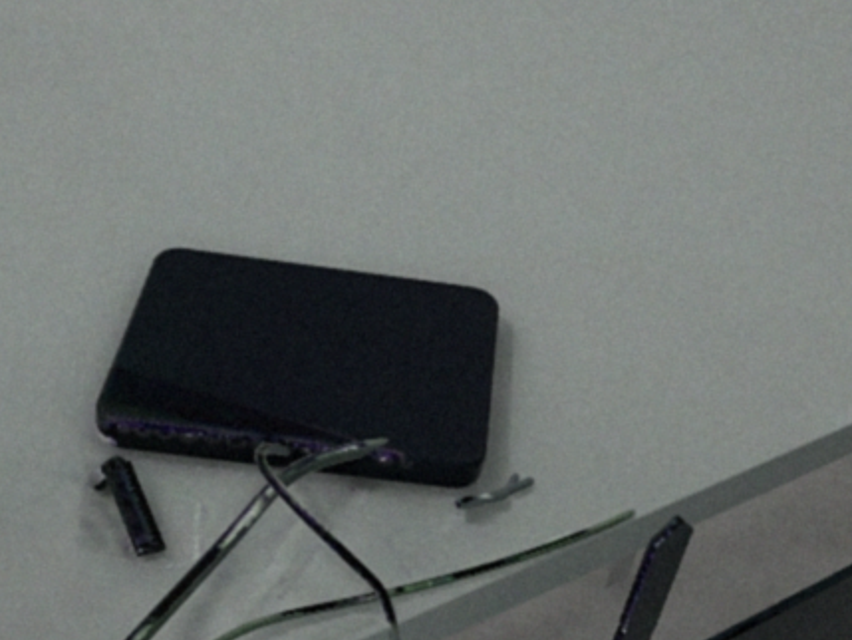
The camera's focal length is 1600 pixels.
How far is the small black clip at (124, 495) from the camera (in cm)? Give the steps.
Real size ~ 4.3 cm
Edges: (103, 463), (162, 550)
Size in the image = sqrt((162 - 103)**2 + (550 - 463)**2) = 105 px
Distance from the camera = focal length * real size / size in the image = 1600 * 4.3 / 105 = 65.5 cm
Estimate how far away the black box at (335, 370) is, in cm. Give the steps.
Real size ~ 16.6 cm
Edges: (119, 344), (492, 389)
Size in the image = sqrt((492 - 119)**2 + (389 - 344)**2) = 376 px
Distance from the camera = focal length * real size / size in the image = 1600 * 16.6 / 376 = 70.6 cm
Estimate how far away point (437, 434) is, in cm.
68.6
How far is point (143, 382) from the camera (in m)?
0.681
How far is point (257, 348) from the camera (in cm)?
71.1
